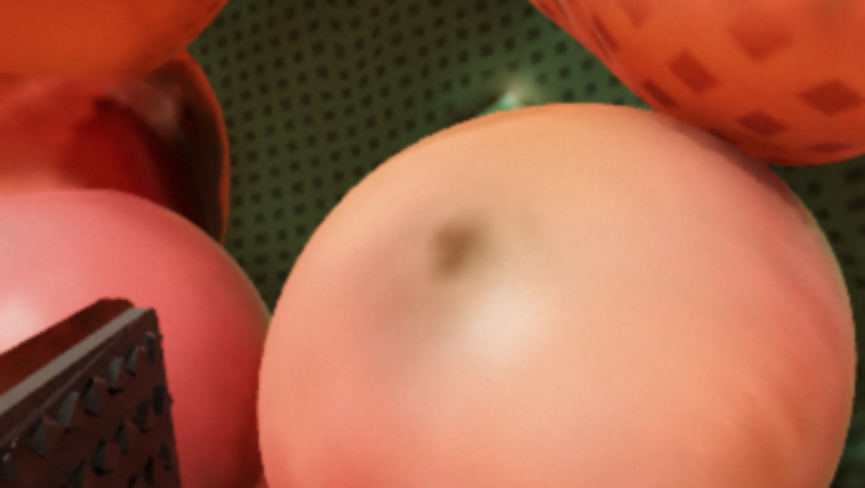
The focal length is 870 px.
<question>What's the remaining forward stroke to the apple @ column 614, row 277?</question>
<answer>9 millimetres</answer>
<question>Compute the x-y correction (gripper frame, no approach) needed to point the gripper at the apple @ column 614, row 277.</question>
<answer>right: 5 millimetres, then up: 13 millimetres</answer>
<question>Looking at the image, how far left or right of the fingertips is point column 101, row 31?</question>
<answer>left: 75 millimetres</answer>
